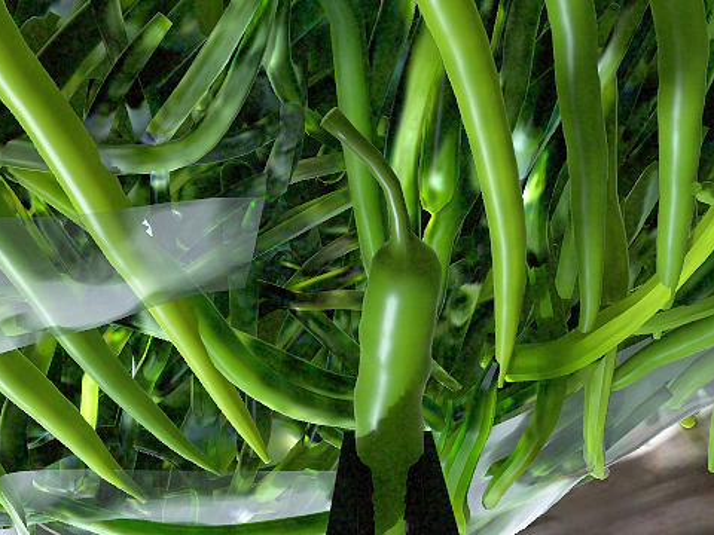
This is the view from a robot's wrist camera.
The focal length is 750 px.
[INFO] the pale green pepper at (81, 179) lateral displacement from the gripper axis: Left: 8 centimetres
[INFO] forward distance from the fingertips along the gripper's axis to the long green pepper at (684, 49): 5 centimetres
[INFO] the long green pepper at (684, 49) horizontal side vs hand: Right
